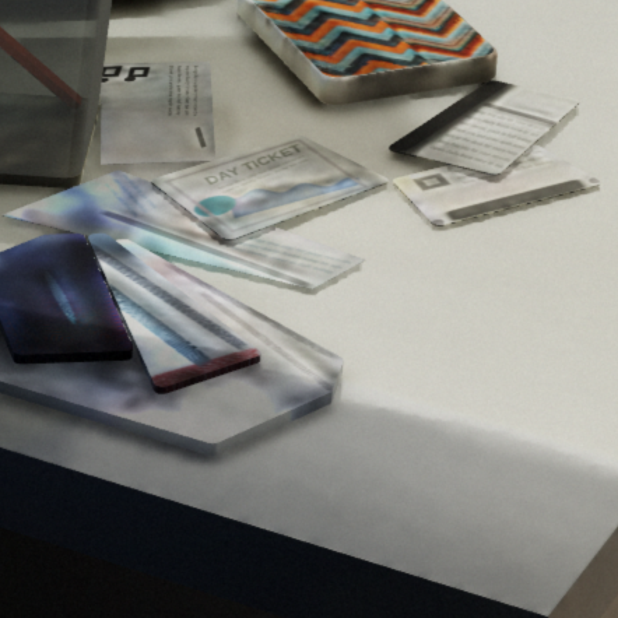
measured distance the zigzag patterned case at (365,53) to the flat angular slab at (257,393) (feet):
0.9
measured distance the card at (467,133) to the leaflet at (112,193) (feet):
0.5
measured distance the surface at (381,448) to the slip at (147,106) (feet):
0.9
